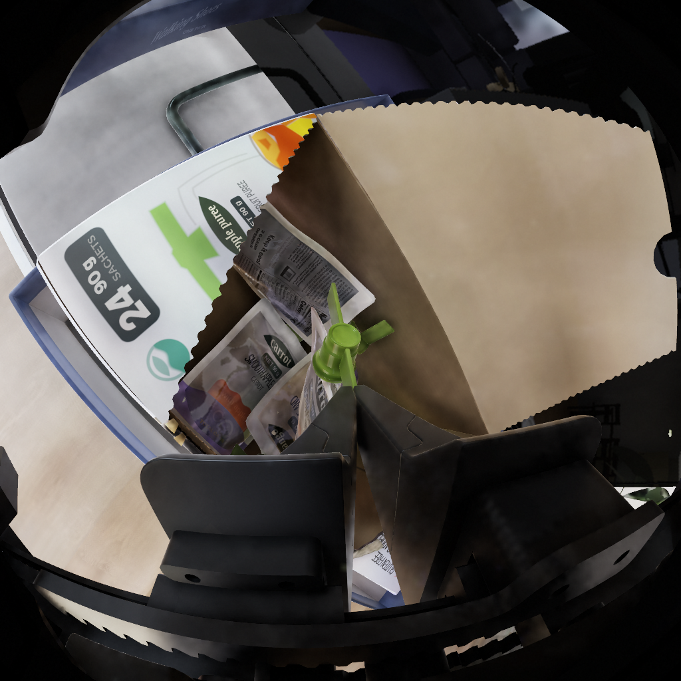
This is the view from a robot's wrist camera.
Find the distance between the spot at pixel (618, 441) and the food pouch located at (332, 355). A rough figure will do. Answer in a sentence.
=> They're about 0.42 metres apart.
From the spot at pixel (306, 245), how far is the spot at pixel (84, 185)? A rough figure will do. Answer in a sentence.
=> I'd say 0.19 metres.
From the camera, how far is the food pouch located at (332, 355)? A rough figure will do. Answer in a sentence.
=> I'd estimate 0.12 metres.
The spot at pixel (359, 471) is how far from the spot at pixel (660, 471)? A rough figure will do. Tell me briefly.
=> About 0.45 metres apart.
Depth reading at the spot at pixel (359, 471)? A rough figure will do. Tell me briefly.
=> Somewhere near 0.27 metres.
